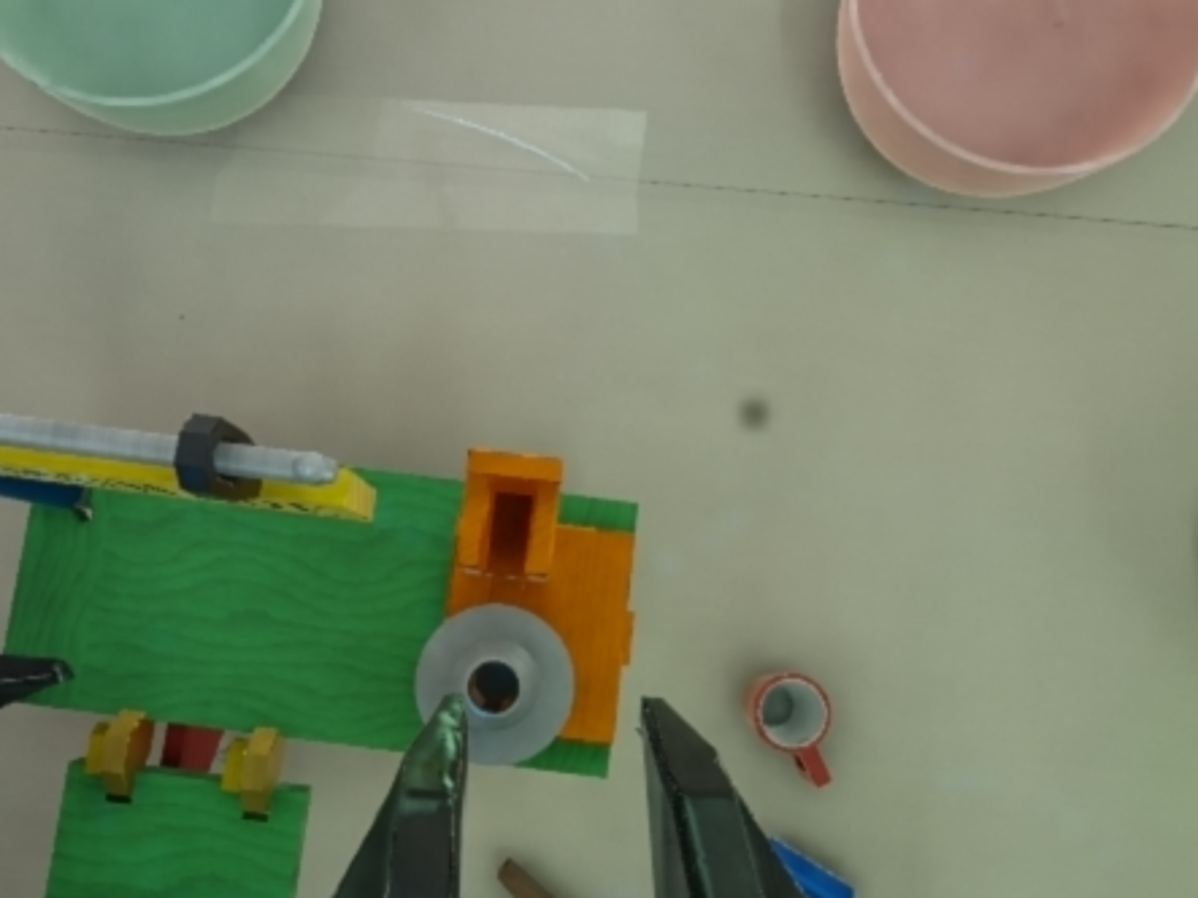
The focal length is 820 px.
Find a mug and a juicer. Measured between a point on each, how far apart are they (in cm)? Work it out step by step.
Mug: at (788, 723), depth ≈ 31.4 cm
Juicer: at (550, 655), depth ≈ 19.3 cm
Gap across the image ≈ 10.5 cm
Depth gap = 31.4 - 19.3 = 12.1 cm
Distance = √(gap across the image² + depth gap²) = √(10.5² + 12.1²) = 16.0 cm
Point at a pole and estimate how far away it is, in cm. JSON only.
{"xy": [71, 439], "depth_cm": 12.6}
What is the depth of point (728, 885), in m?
0.10
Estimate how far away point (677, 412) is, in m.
0.33
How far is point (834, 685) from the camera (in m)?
0.32
